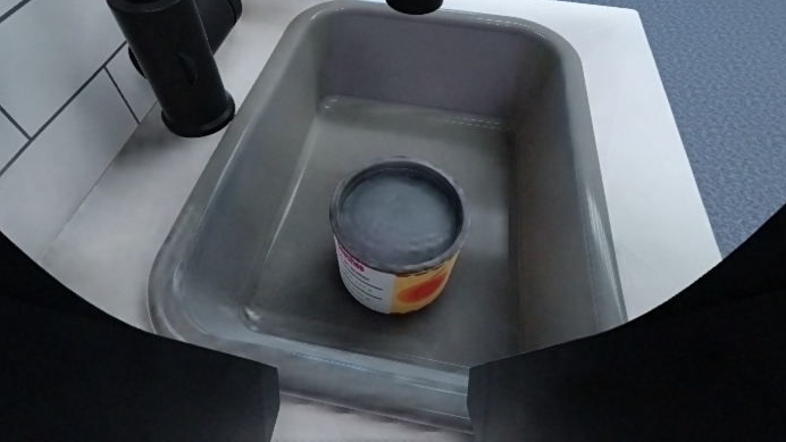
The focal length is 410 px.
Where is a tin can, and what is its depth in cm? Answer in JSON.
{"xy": [424, 289], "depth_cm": 19.4}
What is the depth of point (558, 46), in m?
0.244
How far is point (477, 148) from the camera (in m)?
0.287
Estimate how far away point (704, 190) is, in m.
0.981
